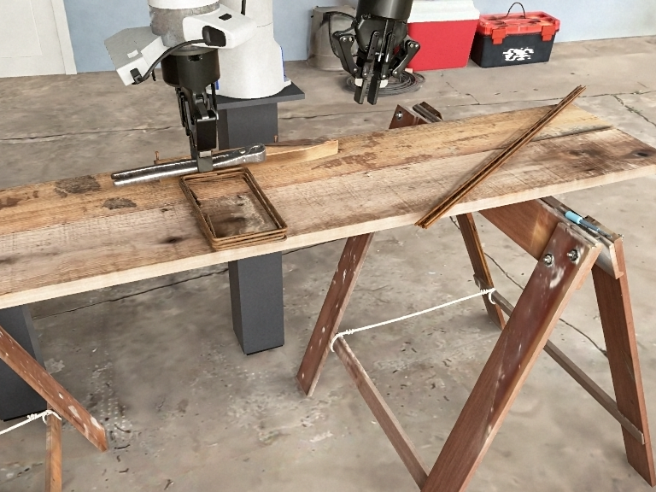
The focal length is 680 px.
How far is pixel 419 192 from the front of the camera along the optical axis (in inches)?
41.94

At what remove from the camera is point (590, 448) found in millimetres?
1557

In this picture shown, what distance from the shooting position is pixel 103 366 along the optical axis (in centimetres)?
180.7

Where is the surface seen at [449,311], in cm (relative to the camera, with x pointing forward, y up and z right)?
(197.0, -19.0, 35.3)

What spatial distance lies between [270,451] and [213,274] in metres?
0.742

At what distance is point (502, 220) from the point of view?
1160 millimetres

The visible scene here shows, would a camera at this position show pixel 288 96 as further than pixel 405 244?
No

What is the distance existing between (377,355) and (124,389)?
2.169 ft

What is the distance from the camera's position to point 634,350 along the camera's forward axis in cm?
116.8

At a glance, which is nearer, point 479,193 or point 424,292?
point 479,193

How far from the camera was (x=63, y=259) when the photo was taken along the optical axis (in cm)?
89.5

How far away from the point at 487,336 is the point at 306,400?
1.792ft

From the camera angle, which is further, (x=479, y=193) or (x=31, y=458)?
(x=31, y=458)

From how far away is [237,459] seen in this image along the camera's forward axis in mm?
1536

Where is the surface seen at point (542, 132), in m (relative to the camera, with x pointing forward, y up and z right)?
(1.279, 0.213, 0.405)

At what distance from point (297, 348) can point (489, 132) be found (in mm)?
847

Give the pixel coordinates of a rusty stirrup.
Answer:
[237, 238]

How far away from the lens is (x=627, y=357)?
1.195 m
